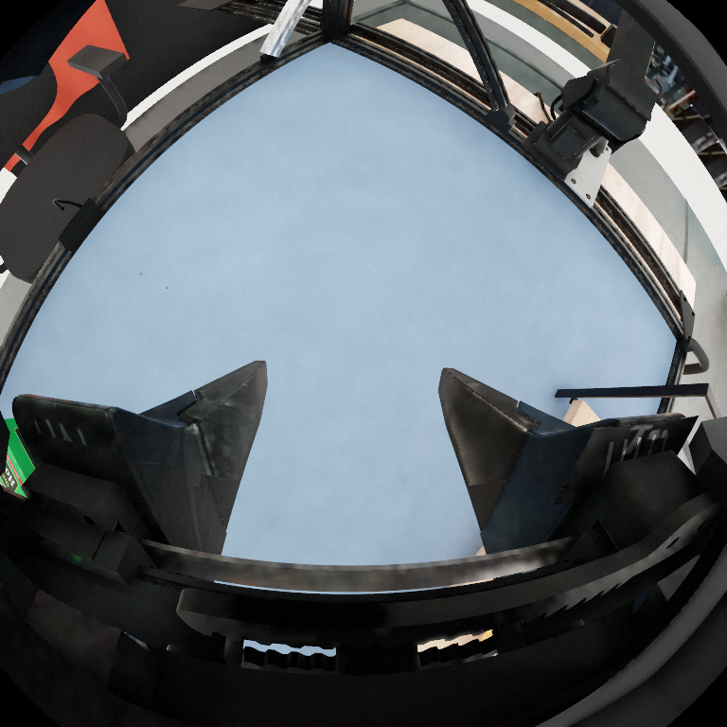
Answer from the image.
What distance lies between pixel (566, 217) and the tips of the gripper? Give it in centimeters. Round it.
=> 40 centimeters.
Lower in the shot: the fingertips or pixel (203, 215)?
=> In the shot, the fingertips appear lower than pixel (203, 215).
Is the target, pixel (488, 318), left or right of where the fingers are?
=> Right, judging by the image.
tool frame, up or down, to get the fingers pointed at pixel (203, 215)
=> The gripper should go up.
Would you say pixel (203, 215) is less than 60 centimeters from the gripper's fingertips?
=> yes
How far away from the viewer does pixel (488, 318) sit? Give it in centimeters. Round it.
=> Pixel (488, 318) sits about 31 centimeters away.
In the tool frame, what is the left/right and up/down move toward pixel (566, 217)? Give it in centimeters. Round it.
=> It's 28 centimeters right and 8 centimeters up.
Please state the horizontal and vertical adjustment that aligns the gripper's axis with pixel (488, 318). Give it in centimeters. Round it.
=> Shift 14 centimeters right and 4 centimeters down.
